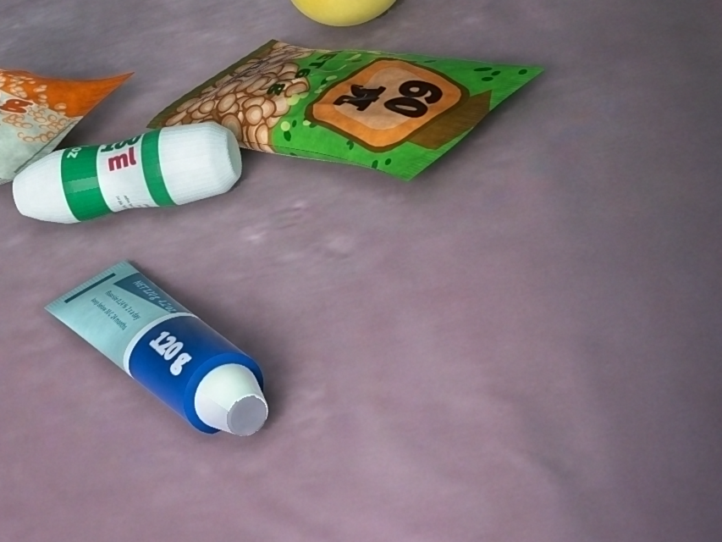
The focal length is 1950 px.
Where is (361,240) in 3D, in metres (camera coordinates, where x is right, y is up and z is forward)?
(0.000, 0.014, 0.912)

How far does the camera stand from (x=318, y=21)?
1111 mm

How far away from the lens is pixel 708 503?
0.693 metres

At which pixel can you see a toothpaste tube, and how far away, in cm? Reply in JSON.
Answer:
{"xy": [120, 301], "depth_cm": 89.1}

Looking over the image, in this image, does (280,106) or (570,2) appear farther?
(570,2)

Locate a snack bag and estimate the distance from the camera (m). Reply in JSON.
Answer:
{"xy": [280, 110], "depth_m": 0.996}

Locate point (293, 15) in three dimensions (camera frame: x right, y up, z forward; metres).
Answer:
(-0.040, 0.151, 1.153)

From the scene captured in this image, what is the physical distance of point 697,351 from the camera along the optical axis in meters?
0.771

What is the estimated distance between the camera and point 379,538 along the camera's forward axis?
724mm

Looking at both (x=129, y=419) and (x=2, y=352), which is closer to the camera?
(x=129, y=419)

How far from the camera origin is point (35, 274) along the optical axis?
966 millimetres

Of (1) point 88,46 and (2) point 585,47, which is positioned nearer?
(2) point 585,47

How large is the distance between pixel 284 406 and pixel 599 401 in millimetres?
136

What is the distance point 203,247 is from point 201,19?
0.278m

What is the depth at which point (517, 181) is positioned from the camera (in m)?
0.919

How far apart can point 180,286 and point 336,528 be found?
21.7cm

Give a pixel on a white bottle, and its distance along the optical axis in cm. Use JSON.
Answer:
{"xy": [96, 173], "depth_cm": 97.7}

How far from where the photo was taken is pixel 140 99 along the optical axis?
1.109 meters

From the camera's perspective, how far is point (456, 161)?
95.1 cm

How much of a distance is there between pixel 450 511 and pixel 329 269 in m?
0.198
